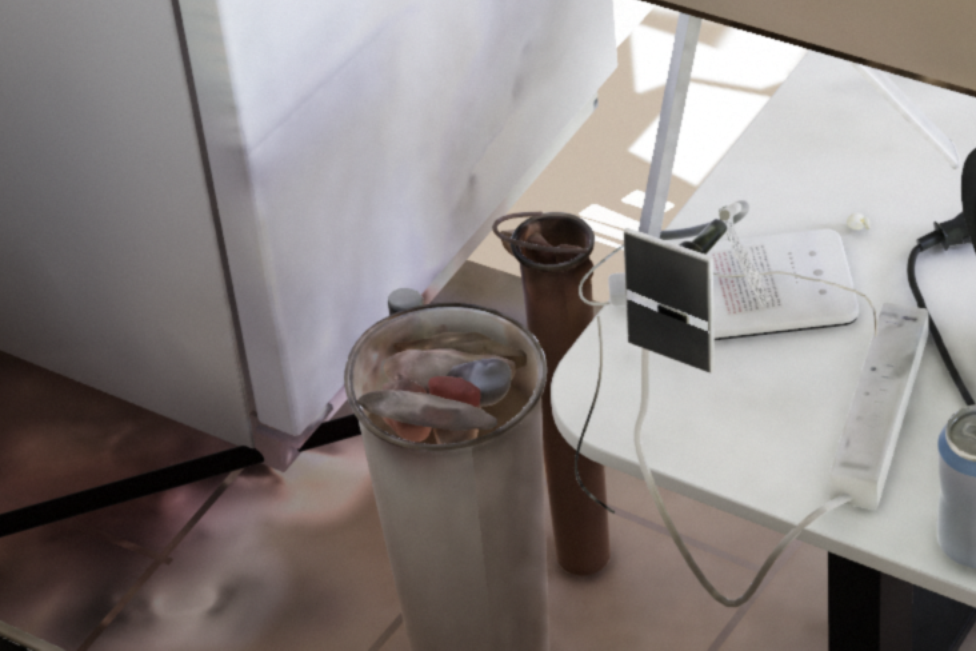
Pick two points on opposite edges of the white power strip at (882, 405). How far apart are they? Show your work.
True size ≈ 4.3 cm
Edges: (853, 397), (905, 412)
Size in the image = √((905 − 853)² + (412 − 397)²) = 54 px
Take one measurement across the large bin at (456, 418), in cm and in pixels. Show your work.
True size ≈ 17.2 cm
Edges: (370, 478), (543, 476)
Size in the image = √((543 − 370)² + (478 − 476)²) = 173 px
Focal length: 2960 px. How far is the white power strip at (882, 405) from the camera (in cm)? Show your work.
Distance from the camera = focal length × true size / size in the image = 2960 × 4.3 / 54 = 235.7 cm
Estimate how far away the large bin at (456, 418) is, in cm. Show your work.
Distance from the camera = focal length × true size / size in the image = 2960 × 17.2 / 173 = 294.3 cm
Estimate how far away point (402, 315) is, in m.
2.934
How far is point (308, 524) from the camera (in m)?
3.343
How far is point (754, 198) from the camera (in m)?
2.570
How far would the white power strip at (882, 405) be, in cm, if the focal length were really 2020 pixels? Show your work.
Distance from the camera = focal length × true size / size in the image = 2020 × 4.3 / 54 = 160.9 cm
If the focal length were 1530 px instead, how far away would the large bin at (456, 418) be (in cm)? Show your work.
Distance from the camera = focal length × true size / size in the image = 1530 × 17.2 / 173 = 152.1 cm
